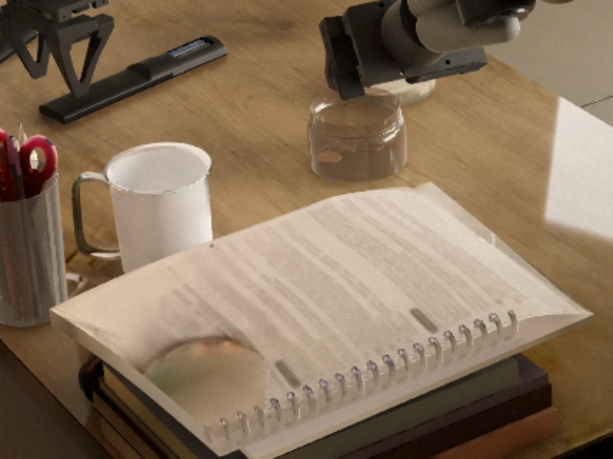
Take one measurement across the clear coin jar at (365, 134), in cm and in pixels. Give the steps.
Physical size ≈ 8.6 cm
Endpoints: (307, 134), (405, 134)
Size in the image = 405 - 307 = 98 px
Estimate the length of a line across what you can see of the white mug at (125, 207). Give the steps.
Physical size ≈ 11.7 cm
Endpoints: (72, 209), (209, 206)
Size in the image = √((209 - 72)² + (209 - 206)²) = 137 px
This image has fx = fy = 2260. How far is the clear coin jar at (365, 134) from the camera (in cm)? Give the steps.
Distance = focal length · physical size / size in the image = 2260 · 8.6 / 98 = 198.3 cm
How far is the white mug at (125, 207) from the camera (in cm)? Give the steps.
Distance = focal length · physical size / size in the image = 2260 · 11.7 / 137 = 193.0 cm
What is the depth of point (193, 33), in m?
2.27
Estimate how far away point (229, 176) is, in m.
2.00
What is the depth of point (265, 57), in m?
2.22
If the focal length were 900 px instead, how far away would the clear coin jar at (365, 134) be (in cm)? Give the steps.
Distance = focal length · physical size / size in the image = 900 · 8.6 / 98 = 79.0 cm
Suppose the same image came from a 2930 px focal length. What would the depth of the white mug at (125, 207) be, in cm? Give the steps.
Distance = focal length · physical size / size in the image = 2930 · 11.7 / 137 = 250.2 cm
